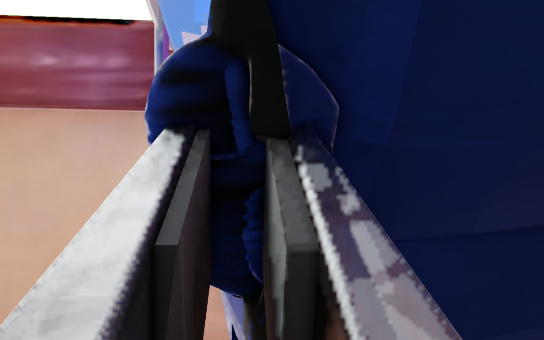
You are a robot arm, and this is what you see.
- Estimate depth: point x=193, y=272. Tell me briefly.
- Point x=193, y=272 sits about 5.4 cm away.
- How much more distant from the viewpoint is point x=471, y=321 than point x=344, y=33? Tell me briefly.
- Roughly 5.9 cm farther from the camera.
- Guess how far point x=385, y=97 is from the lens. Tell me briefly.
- I'd say 8.7 cm.
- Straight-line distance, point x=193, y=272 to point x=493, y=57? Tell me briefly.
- About 7.2 cm.
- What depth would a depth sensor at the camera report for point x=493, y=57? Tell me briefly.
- Maybe 8.8 cm.
